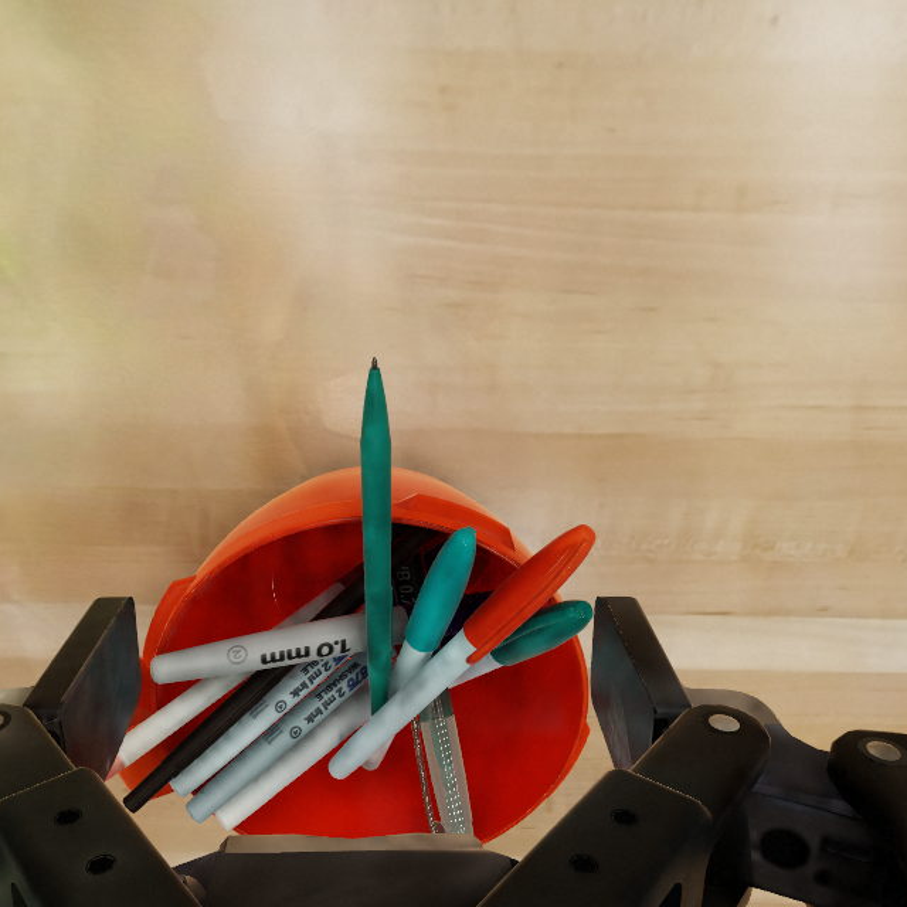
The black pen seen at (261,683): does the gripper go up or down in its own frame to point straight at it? Down
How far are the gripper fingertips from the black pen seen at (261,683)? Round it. 5 inches
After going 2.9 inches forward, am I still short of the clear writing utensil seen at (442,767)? Yes
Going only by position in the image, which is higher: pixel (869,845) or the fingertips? The fingertips
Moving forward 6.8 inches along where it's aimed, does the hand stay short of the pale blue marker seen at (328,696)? No
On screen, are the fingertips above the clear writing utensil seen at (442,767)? Yes
